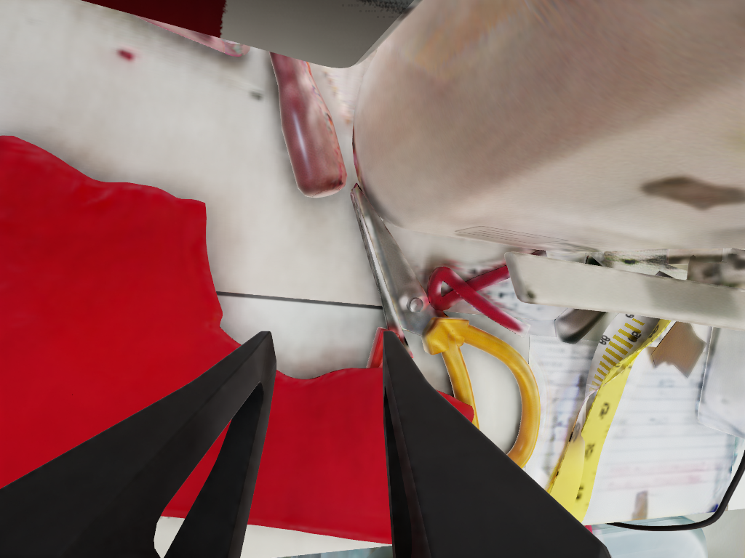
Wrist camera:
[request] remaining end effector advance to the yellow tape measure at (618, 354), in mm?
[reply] Around 69 millimeters to go.
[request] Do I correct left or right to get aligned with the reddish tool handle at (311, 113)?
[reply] Looks like left.
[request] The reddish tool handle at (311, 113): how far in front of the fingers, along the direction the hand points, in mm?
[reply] Approx. 80 millimeters.
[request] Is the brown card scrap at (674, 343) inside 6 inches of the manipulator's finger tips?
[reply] no
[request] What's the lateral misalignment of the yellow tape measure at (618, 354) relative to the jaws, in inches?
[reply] 5.7 inches to the right, roughly.
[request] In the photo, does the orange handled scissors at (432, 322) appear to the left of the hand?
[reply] no
